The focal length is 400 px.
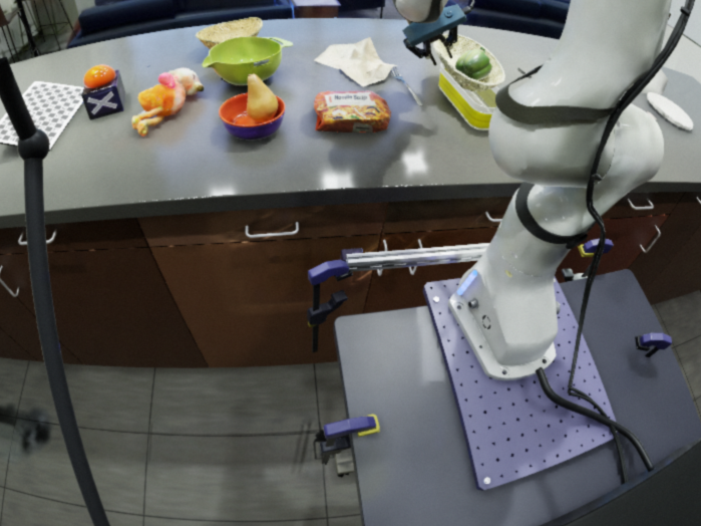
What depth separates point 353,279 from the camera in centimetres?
97.2

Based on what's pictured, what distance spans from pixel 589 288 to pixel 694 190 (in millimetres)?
828

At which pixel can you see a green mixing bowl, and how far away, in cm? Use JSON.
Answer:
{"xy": [231, 60], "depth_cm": 93.5}

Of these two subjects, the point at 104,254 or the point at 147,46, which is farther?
the point at 147,46

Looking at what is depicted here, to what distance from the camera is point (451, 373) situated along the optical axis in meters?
0.58

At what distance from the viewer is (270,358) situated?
1290 mm

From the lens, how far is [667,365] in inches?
24.41

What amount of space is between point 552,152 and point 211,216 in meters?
0.60

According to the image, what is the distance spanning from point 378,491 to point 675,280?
1820 mm

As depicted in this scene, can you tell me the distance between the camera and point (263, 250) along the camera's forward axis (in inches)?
32.79

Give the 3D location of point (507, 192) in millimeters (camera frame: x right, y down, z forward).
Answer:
(331, -140, 778)

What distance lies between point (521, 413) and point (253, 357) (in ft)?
3.05

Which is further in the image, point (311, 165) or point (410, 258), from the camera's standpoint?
point (311, 165)

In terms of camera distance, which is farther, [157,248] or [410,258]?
[157,248]

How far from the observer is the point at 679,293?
1640mm

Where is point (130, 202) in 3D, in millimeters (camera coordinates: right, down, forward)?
(-397, -107, 638)

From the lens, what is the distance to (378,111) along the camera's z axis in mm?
809

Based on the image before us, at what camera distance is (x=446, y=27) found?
691 millimetres
